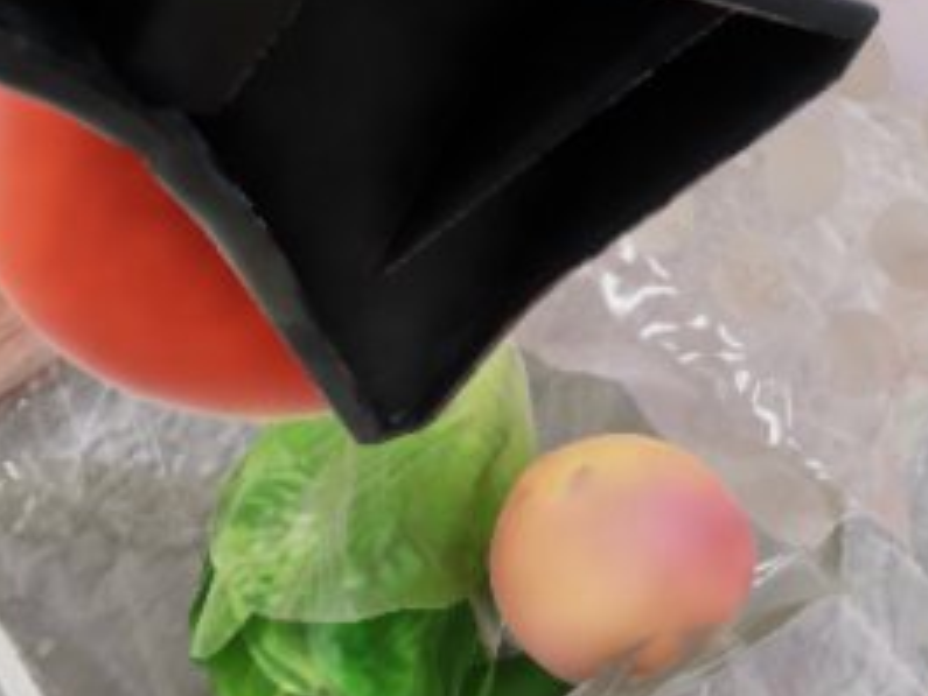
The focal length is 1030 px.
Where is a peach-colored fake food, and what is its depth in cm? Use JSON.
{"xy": [572, 550], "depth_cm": 26.0}
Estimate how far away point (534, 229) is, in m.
0.117
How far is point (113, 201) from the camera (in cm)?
10.0
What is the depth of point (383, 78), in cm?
8.6
